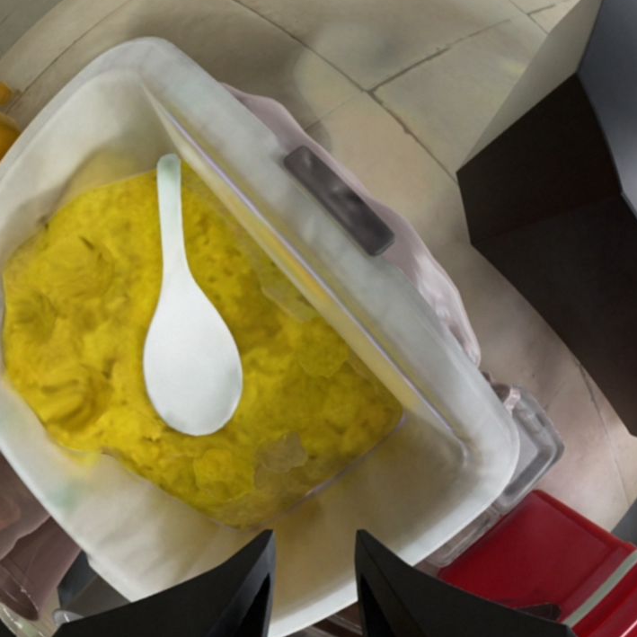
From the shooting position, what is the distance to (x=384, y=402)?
0.22 metres

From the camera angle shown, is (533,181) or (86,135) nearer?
(86,135)

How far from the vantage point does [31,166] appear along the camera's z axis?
4.76 inches

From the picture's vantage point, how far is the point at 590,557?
8.14 inches

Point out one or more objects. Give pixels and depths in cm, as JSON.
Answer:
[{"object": "white plastic spoon", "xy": [173, 363], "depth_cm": 19.6}]

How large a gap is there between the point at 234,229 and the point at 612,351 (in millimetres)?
404

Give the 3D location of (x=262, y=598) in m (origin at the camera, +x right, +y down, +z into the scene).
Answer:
(-0.015, 0.078, 0.066)

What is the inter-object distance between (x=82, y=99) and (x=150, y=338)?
155 mm

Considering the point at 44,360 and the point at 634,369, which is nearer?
the point at 44,360

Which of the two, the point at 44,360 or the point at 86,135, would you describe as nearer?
the point at 86,135

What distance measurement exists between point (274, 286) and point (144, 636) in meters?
0.20

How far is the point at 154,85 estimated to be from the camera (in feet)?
0.38

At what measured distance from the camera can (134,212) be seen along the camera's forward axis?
20.0 cm

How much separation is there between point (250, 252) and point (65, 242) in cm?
13.4

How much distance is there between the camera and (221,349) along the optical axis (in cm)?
19.9

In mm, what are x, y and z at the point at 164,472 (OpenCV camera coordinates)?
(-114, 114, 205)

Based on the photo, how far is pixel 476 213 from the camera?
12.04 inches

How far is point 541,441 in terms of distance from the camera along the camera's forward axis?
35.4 cm
